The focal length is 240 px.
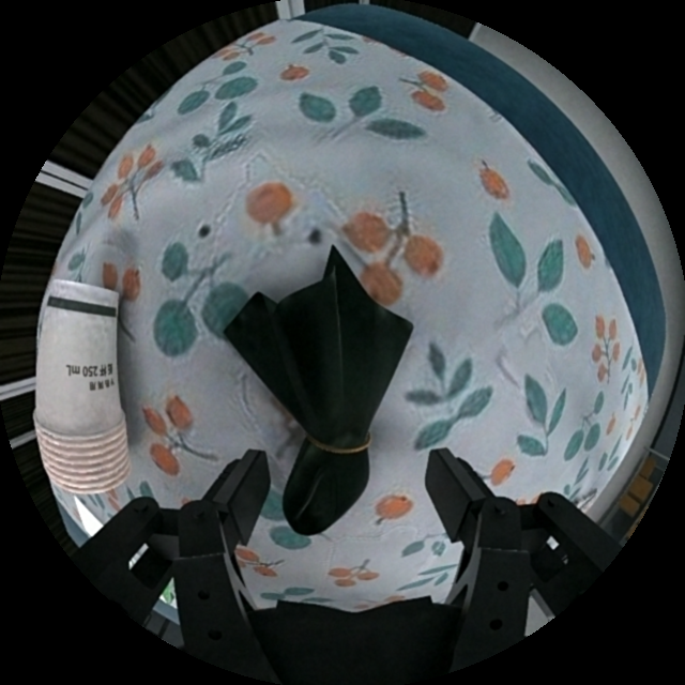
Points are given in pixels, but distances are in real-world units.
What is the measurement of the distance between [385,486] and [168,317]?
0.163 m

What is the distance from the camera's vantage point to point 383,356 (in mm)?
92

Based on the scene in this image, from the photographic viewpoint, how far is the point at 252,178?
10.2 cm

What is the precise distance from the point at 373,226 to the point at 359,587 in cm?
28.9

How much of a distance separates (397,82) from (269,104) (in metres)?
0.090

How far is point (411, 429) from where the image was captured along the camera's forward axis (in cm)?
12.1

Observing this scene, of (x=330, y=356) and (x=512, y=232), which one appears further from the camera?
(x=512, y=232)

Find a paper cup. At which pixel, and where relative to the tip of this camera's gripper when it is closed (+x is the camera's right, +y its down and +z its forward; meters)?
[119, 482], offset (-0.143, 0.033, -0.008)

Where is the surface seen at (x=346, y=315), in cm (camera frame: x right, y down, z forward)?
(0.1, -1.0, 8.7)

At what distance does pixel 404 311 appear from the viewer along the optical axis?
0.373ft

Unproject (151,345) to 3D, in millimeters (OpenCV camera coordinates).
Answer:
(-118, 2, 115)

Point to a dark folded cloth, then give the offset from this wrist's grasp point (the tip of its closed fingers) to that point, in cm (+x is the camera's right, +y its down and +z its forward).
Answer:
(335, 355), offset (-0.5, -5.0, -1.1)

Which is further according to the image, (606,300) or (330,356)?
(606,300)

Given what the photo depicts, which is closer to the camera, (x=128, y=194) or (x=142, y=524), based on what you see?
(x=142, y=524)

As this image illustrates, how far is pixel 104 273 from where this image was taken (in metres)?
0.106

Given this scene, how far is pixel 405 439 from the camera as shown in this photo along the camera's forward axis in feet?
0.400

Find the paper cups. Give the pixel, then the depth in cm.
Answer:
(106, 459), 7.8 cm

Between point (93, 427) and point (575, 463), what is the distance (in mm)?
370

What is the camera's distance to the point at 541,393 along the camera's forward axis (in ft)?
0.393

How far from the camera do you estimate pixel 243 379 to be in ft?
0.385
